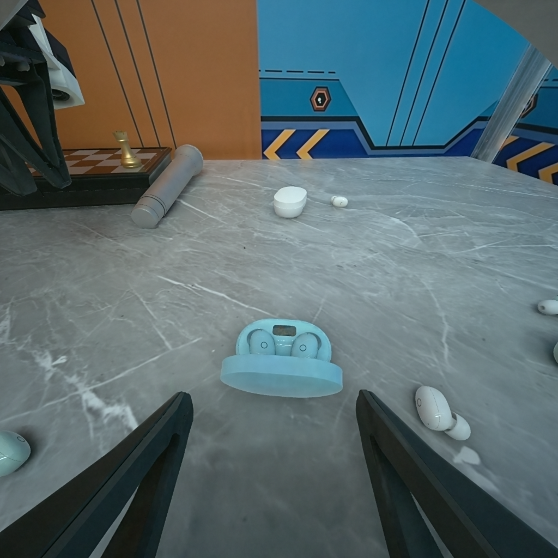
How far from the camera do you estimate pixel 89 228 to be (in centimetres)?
27.7

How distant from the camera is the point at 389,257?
239 mm

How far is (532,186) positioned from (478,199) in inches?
6.25

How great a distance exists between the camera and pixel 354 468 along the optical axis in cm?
10.9

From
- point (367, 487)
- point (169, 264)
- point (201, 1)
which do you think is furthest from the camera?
point (201, 1)

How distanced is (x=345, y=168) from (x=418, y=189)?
0.160 m

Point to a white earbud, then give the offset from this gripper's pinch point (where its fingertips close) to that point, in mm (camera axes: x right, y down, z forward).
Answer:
(431, 410), offset (82, 16, 24)

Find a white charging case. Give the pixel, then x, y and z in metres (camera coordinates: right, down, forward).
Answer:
[292, 196], at (0.018, -0.108, 0.290)

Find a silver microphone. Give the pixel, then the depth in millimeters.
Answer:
[192,159], 389 millimeters

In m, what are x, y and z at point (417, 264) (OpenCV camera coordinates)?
(0.144, -0.015, 0.231)

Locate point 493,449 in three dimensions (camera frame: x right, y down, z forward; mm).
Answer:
(112, 89, 116)

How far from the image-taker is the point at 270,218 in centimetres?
30.1

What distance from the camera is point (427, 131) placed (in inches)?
22.15

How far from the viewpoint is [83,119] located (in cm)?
47.3

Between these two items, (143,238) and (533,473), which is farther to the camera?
(143,238)

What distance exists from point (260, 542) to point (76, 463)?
0.096 metres

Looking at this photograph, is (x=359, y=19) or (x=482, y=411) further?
(x=359, y=19)

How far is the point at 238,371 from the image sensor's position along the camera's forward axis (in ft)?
0.310

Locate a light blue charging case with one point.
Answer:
[304, 384]

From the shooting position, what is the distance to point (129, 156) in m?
0.313

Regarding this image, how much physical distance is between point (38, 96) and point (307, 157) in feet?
1.699
